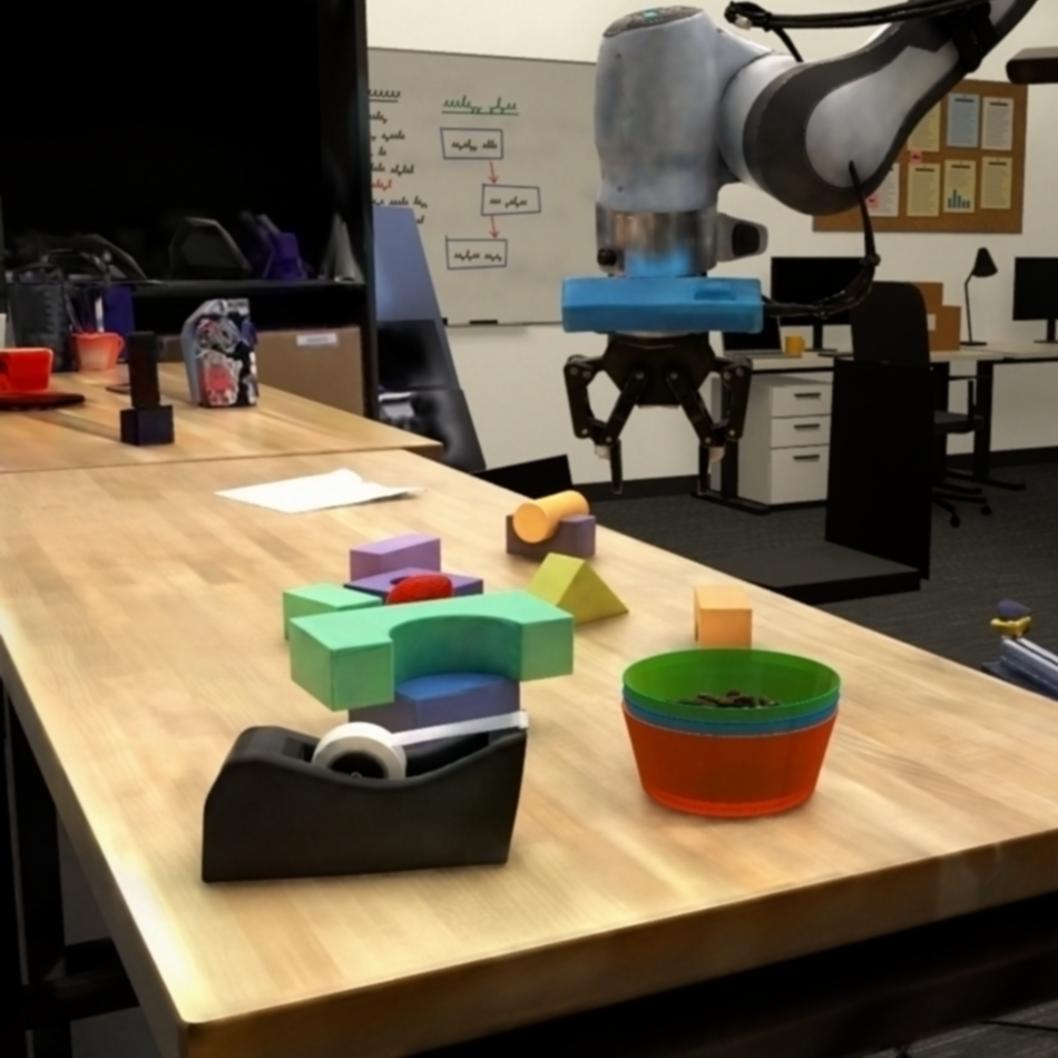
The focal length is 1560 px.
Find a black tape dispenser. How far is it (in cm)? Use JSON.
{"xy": [285, 784], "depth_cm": 72.7}
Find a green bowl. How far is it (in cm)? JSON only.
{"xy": [722, 666], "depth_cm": 91.0}
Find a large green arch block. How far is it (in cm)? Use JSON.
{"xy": [540, 632], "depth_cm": 93.0}
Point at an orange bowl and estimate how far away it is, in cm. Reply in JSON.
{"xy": [693, 784], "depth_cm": 81.5}
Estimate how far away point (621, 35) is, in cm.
105.5
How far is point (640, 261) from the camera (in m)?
1.097
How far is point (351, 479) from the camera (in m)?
1.874
